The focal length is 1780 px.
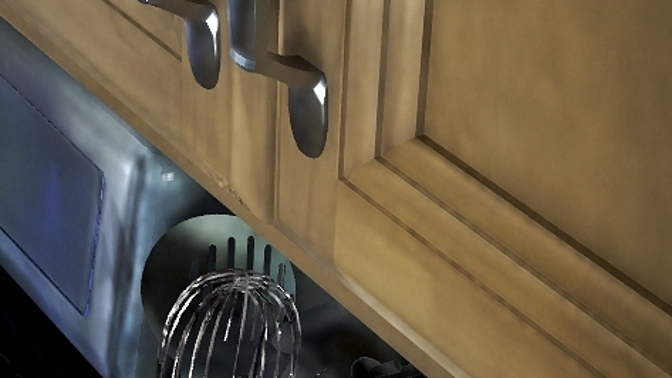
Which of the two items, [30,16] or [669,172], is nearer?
[669,172]

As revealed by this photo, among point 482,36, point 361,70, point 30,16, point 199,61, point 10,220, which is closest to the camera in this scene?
point 482,36

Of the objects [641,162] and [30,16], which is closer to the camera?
[641,162]

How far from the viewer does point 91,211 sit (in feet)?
3.443

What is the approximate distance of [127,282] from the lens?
1.025 m

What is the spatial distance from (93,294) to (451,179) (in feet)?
2.161

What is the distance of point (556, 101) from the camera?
396 millimetres

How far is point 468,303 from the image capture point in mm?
425

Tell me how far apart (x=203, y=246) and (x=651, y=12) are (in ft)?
2.066

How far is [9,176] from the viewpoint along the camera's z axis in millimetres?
1137

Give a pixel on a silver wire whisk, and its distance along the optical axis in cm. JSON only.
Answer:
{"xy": [246, 284], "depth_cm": 89.8}

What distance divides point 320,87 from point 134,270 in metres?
0.582

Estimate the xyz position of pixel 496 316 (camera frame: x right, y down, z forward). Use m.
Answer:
(0.038, 0.030, 0.417)

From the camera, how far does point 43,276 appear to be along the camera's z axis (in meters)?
1.115

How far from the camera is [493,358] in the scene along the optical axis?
0.423 meters

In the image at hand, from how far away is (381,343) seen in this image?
3.040ft

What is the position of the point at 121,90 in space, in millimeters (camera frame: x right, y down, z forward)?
(-67, -31, 554)

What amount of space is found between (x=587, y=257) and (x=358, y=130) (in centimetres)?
7.8
